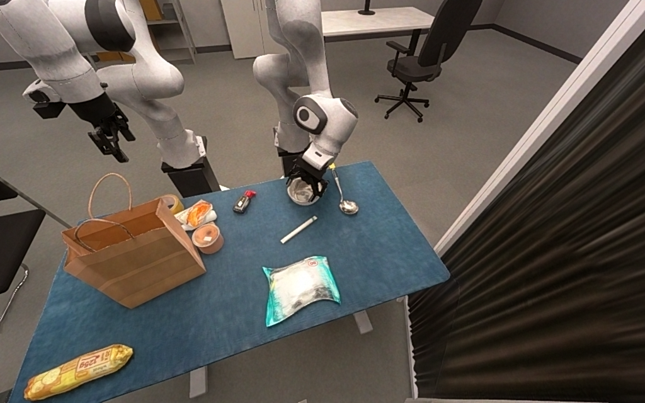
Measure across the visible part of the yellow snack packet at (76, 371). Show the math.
Actual size ≈ 5.9 cm
Opposite edges: (72, 360), (82, 383)
Size in pixels = √((82 − 72)² + (383 − 360)²) = 25 px
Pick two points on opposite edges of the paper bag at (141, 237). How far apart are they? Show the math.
Actual size ≈ 27.1 cm
Opposite edges: (107, 295), (163, 201)
Size in pixels = √((163 − 107)² + (295 − 201)²) = 109 px
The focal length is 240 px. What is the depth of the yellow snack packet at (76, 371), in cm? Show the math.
Distance = focal length × actual size ÷ size in pixels = 240 × 5.9 ÷ 25 = 56.6 cm
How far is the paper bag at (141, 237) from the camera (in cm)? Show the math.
Distance = focal length × actual size ÷ size in pixels = 240 × 27.1 ÷ 109 = 59.7 cm
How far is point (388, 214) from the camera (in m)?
0.919
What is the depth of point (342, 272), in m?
0.766
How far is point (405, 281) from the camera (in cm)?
75.3
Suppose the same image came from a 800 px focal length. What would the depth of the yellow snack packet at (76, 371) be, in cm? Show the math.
Distance = focal length × actual size ÷ size in pixels = 800 × 5.9 ÷ 25 = 188.8 cm
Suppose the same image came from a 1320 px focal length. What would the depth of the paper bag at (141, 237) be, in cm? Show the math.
Distance = focal length × actual size ÷ size in pixels = 1320 × 27.1 ÷ 109 = 328.2 cm
